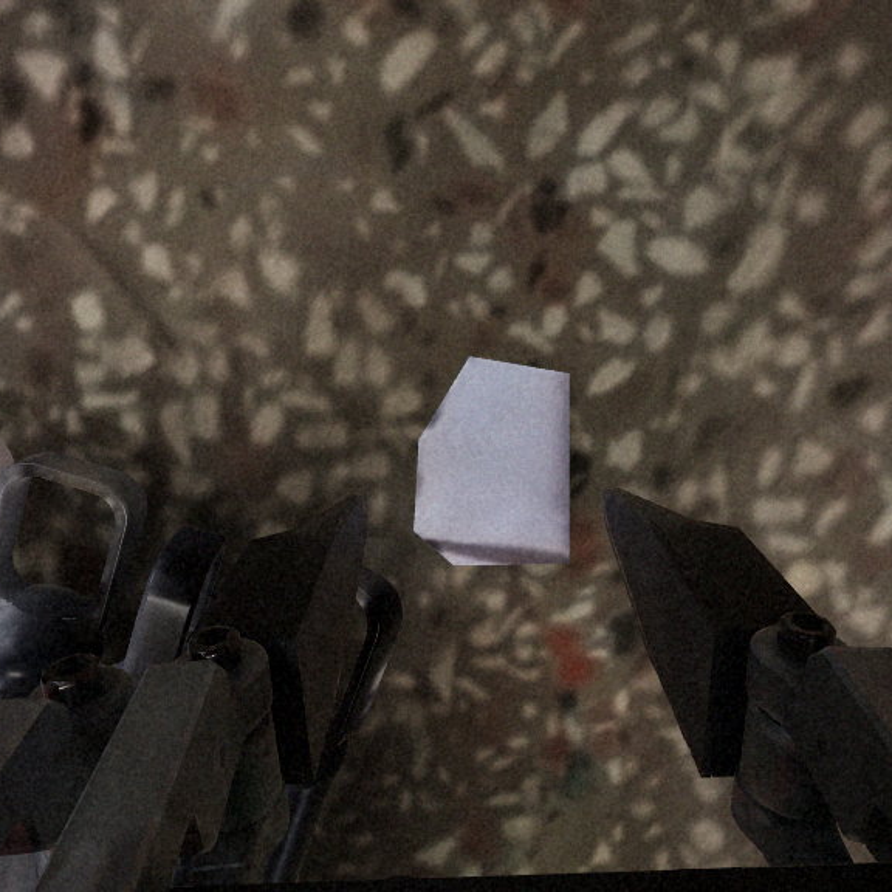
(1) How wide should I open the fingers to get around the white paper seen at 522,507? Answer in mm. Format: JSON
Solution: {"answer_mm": 33}
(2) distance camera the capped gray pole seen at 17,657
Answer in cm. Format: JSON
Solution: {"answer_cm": 14.0}
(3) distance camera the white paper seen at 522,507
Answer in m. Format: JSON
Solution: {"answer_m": 0.154}
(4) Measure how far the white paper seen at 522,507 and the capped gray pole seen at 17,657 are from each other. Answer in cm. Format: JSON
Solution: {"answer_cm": 10.7}
